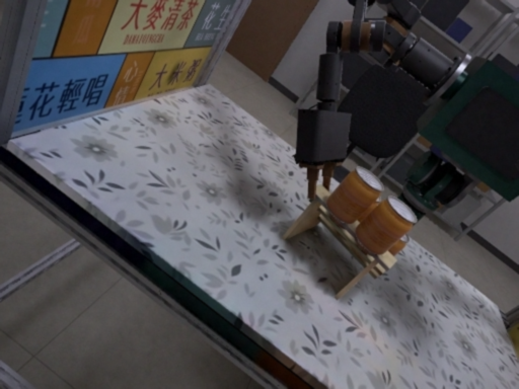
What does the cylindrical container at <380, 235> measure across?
6.5 cm
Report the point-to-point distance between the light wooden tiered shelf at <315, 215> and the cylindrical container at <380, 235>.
18.7 cm
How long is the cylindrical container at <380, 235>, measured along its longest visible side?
10.5 cm
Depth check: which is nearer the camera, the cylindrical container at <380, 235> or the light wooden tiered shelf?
the cylindrical container
